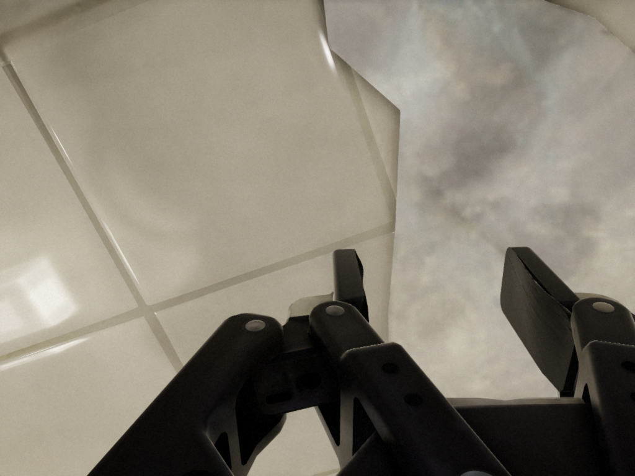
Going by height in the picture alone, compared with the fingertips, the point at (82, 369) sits lower.
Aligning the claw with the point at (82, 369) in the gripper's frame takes 14cm left and 7cm down.
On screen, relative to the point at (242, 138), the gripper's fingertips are lower.
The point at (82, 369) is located 16cm from the end effector's fingertips.
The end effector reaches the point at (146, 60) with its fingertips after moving 10cm left, 6cm up and 4cm forward.
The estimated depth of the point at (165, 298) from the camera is 22cm.
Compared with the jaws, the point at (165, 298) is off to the left.
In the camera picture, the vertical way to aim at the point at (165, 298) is down.
